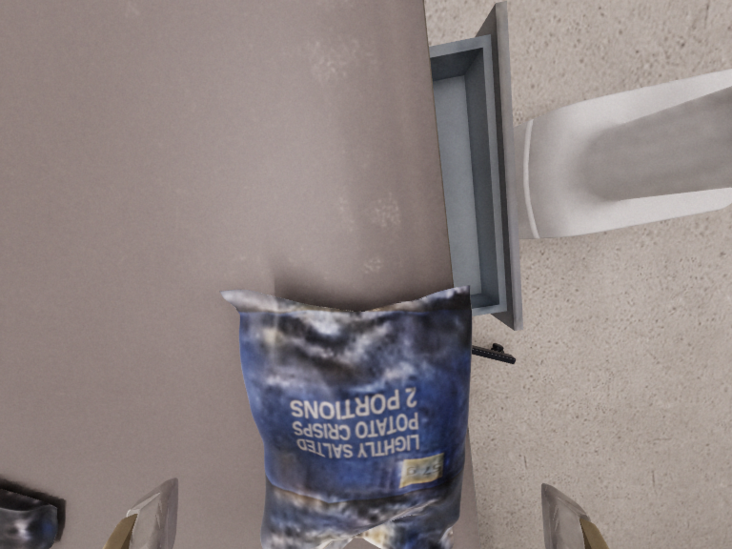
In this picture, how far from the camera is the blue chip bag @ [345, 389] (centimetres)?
About 12.2 centimetres.
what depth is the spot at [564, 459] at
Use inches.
That's 48.3 inches.
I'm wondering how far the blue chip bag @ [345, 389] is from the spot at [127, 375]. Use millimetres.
Best guess: 162 millimetres.
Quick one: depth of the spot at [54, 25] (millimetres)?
The depth is 131 millimetres.
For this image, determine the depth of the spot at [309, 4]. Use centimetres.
12.9 centimetres.
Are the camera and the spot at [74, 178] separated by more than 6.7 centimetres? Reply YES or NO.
YES
